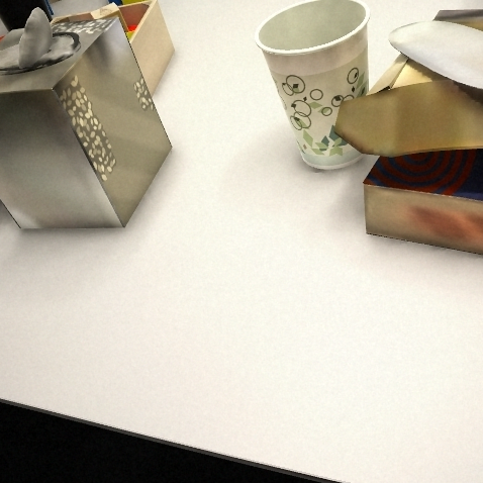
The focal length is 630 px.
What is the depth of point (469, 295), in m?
0.396
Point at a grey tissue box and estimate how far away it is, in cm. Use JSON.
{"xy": [55, 136], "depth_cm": 46.1}
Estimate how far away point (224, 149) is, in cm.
57.8
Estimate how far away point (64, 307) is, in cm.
46.3
